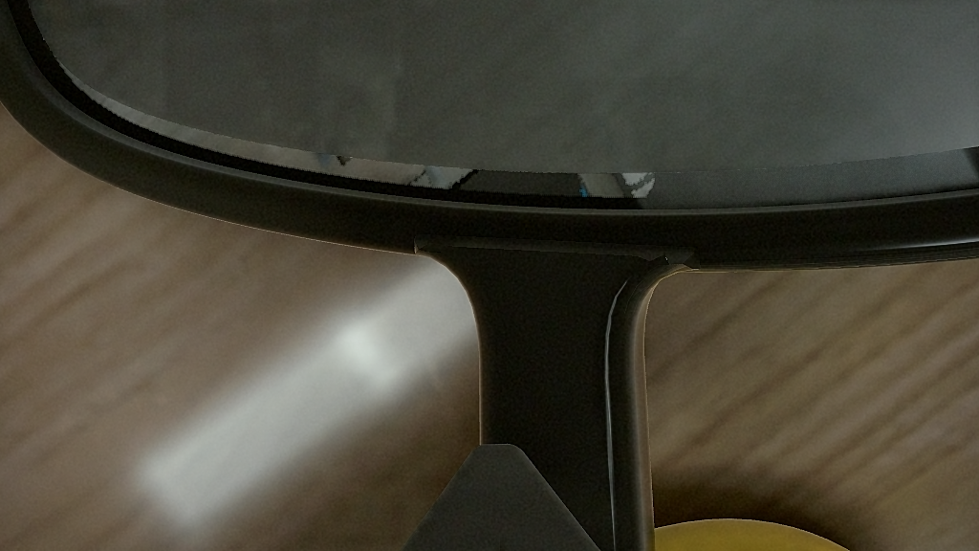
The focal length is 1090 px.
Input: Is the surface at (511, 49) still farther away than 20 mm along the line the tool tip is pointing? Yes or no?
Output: yes
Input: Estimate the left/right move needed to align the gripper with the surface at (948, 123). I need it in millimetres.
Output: right 47 mm
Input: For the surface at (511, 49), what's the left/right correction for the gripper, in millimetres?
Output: right 2 mm
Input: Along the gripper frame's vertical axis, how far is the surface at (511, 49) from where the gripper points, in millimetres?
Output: up 37 mm
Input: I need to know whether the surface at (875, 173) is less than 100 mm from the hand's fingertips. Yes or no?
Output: yes
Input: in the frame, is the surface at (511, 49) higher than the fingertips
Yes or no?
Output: yes
